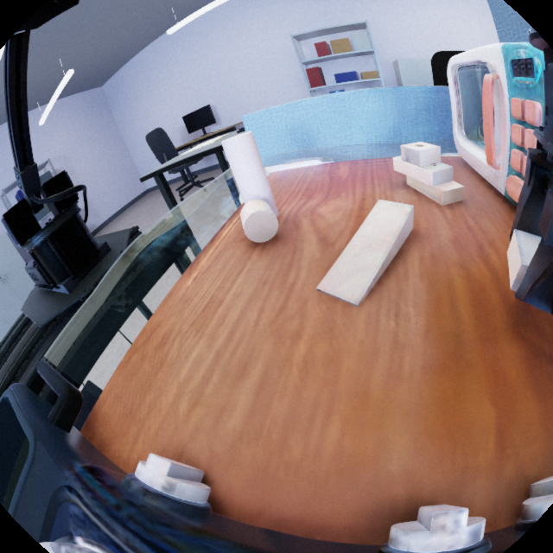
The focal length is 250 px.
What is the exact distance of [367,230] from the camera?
6.30 inches

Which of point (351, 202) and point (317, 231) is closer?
point (317, 231)

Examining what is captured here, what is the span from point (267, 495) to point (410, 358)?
3.36 inches

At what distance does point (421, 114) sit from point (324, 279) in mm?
458

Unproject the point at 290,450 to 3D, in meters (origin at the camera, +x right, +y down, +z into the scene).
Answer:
(0.006, 0.070, 0.082)

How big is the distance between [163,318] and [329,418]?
0.138 meters

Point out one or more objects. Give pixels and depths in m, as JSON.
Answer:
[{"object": "long wooden wedge block", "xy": [359, 276], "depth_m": 0.139}, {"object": "white rectangular block", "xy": [442, 172], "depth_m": 0.173}, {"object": "tall cylinder", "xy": [247, 158], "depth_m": 0.199}, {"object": "stove knob", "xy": [177, 474], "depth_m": 0.062}]

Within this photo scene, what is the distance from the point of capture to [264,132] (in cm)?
49.5

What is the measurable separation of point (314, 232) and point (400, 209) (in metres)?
0.074

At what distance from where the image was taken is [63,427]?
0.262 ft

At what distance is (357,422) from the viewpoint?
3.31 inches

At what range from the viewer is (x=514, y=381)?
65 mm

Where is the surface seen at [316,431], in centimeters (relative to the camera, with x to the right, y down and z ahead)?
(1.6, 6.3, 8.6)

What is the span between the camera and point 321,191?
0.265 m

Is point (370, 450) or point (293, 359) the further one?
point (293, 359)

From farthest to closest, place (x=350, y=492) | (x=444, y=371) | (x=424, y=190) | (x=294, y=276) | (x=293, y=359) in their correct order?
(x=424, y=190) > (x=294, y=276) > (x=293, y=359) > (x=444, y=371) > (x=350, y=492)

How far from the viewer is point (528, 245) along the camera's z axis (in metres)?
0.071

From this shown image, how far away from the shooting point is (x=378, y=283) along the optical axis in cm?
13.8
